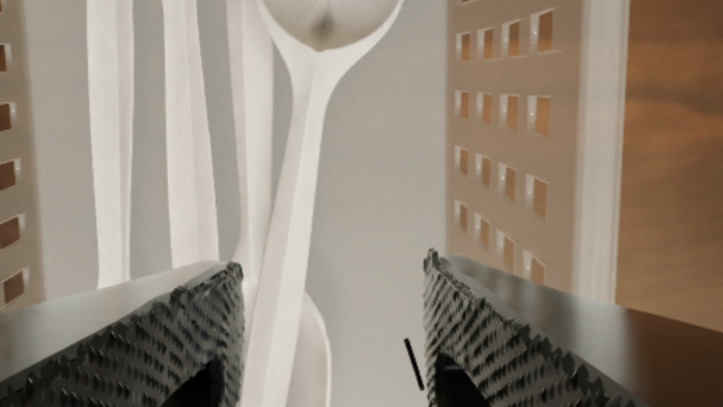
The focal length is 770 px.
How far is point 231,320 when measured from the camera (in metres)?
0.092

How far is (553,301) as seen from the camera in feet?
0.200

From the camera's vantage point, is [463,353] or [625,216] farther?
[625,216]

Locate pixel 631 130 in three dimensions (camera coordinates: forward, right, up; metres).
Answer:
(0.200, 0.070, 0.019)

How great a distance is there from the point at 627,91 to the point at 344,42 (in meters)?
0.075

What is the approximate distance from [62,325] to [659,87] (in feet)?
0.590

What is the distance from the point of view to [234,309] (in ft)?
0.305

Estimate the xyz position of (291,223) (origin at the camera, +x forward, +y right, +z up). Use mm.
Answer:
(179, -16, -5)

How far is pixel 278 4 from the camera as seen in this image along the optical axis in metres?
0.181

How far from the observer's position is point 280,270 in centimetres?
18.0

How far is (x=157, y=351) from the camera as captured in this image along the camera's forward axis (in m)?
0.061

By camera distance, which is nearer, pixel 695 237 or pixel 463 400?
pixel 463 400

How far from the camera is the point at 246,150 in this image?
0.182 m

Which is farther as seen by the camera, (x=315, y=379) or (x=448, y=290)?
(x=315, y=379)

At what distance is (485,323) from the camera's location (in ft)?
0.206

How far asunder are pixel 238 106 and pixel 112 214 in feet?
0.138

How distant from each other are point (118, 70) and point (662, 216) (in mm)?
145

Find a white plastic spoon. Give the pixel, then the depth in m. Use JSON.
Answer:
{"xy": [113, 72], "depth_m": 0.186}
